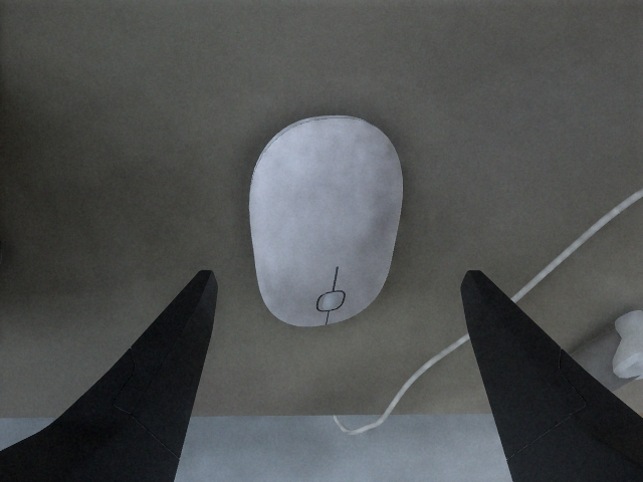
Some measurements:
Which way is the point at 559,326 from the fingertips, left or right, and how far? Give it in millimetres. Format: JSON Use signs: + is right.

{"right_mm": 171}

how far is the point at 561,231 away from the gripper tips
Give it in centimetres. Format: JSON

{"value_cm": 14}

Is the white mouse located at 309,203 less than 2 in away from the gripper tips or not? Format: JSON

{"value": true}

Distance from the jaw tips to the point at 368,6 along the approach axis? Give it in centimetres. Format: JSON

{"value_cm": 4}

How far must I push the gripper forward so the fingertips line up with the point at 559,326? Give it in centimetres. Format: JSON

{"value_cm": 6}

